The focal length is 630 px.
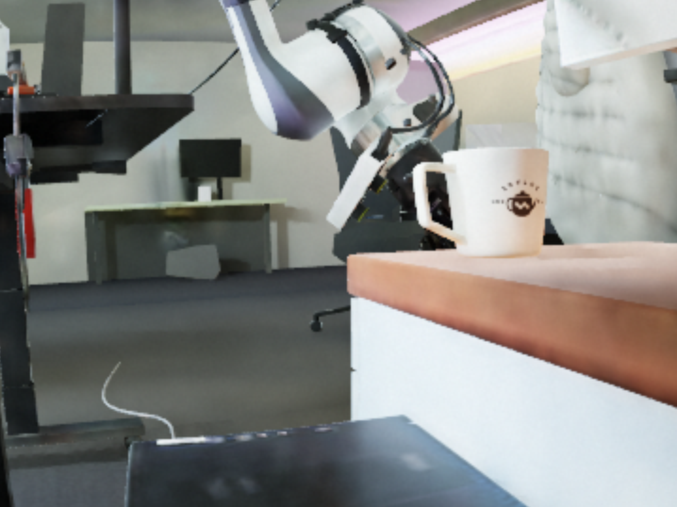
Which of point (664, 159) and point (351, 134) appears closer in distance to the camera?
point (351, 134)

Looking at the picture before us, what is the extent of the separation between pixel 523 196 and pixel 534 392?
0.693 feet

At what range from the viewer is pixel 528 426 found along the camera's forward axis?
0.33 meters

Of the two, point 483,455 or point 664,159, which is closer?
point 483,455

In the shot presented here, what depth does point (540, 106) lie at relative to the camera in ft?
3.28

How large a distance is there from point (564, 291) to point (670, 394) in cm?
8.5

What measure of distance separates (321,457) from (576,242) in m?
0.69

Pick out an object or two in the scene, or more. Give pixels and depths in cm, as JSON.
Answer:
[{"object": "white mug", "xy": [489, 210], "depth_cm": 50.1}]

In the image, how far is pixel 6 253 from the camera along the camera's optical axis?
1338 millimetres

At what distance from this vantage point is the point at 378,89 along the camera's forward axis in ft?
2.14

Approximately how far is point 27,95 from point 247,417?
4.635 feet

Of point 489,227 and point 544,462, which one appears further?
point 489,227

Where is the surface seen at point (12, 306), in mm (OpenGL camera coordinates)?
(-771, -124, -1347)

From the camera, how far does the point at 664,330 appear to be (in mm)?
232

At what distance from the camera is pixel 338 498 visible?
336 millimetres

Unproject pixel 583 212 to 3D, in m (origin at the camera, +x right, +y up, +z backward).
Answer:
(0.373, 0.063, -0.907)

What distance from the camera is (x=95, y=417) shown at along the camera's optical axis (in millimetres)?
1803

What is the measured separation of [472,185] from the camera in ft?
1.66
